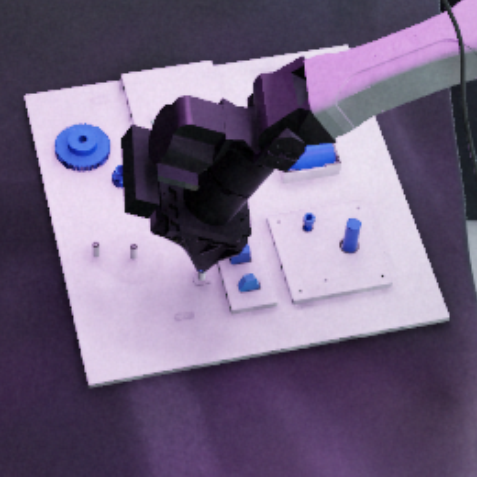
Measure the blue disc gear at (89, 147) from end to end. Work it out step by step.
Physical size ≈ 6.0 cm
Edges: (55, 147), (109, 147)
Size in pixels = 109 - 55 = 54 px
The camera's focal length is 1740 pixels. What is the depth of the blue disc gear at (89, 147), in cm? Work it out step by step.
Depth = focal length × physical size / size in pixels = 1740 × 6.0 / 54 = 193.3 cm
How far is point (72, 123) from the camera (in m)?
1.956
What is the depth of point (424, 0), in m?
2.107
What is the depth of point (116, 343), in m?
1.785
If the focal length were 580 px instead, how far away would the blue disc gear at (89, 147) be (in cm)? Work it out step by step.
Depth = focal length × physical size / size in pixels = 580 × 6.0 / 54 = 64.4 cm
